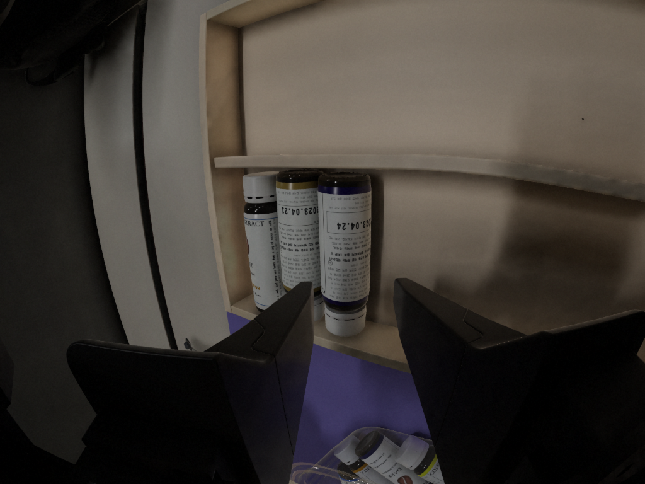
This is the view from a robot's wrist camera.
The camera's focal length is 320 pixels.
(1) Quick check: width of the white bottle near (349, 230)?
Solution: about 2.3cm
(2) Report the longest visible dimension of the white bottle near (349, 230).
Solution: about 6.4cm
